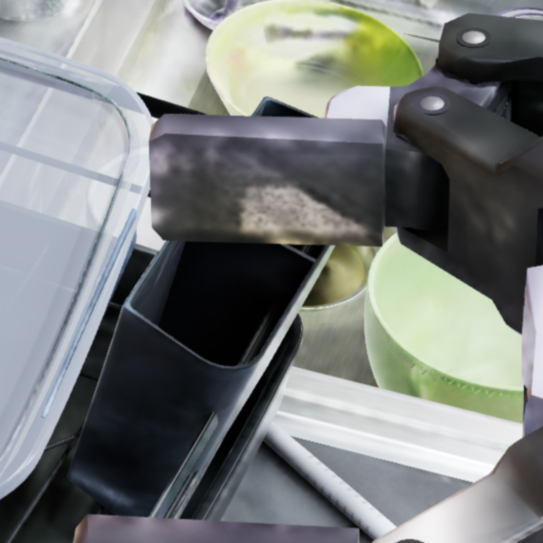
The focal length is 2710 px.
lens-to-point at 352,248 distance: 1.534 m
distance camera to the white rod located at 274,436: 1.195 m
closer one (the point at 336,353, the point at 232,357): the point at 232,357
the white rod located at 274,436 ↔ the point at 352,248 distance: 0.353 m
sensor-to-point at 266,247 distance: 1.074 m
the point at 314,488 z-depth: 1.187 m
